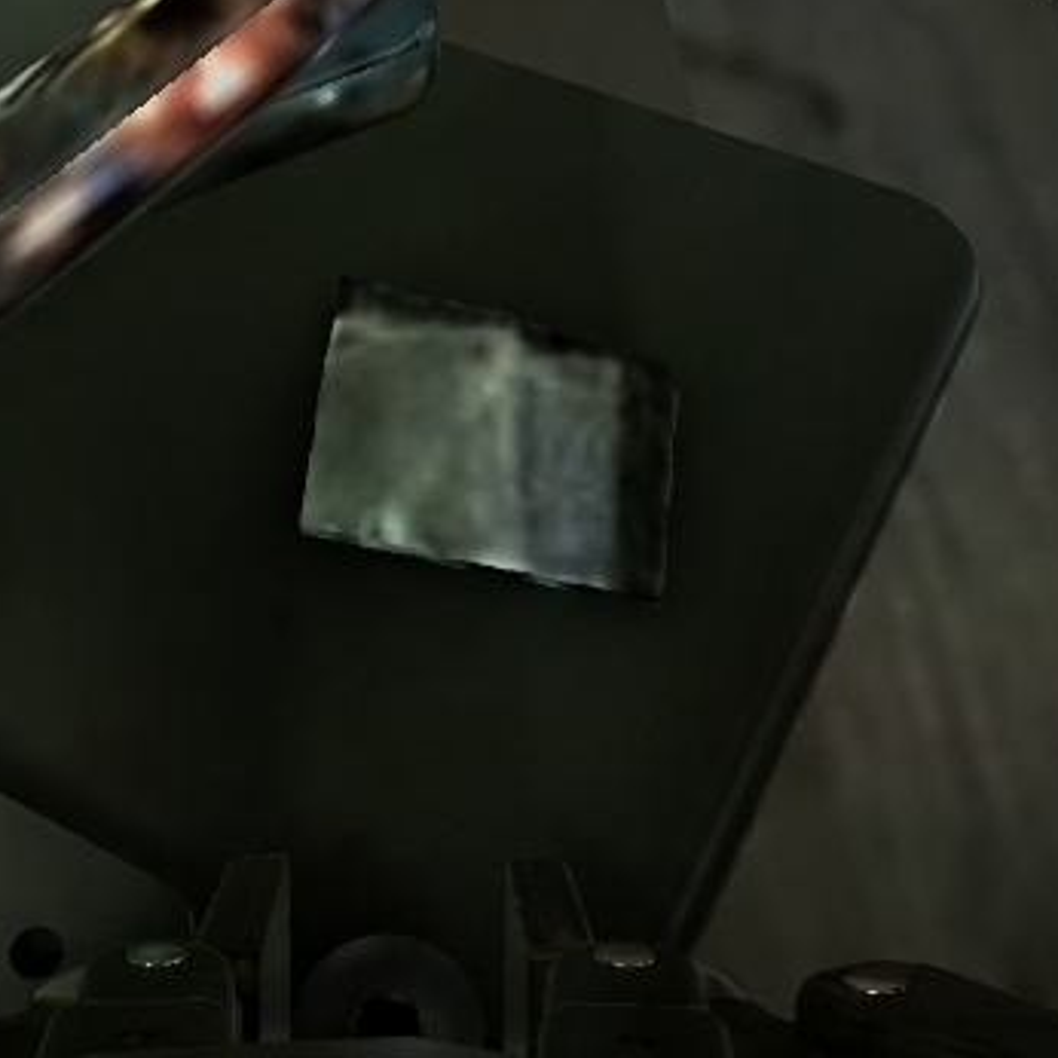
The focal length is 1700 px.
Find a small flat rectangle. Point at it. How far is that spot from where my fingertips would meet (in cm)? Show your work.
Where the fingertips would meet: at (397, 951), depth ≈ 17.7 cm
Small flat rectangle: at (515, 420), depth ≈ 22.3 cm
Forward = object depth - fingertip depth = 22.3 - 17.7 = 4.6 cm
Right of the fingertips ≈ 1.5 cm
Down from the fingertips ≈ -5.7 cm
Distance = √(forward² + right² + down²) = √(4.6² + 1.5² + (-5.7)²) = 7.5 cm
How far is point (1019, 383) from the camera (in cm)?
137.6
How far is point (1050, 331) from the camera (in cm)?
140.7
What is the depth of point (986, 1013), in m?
0.12
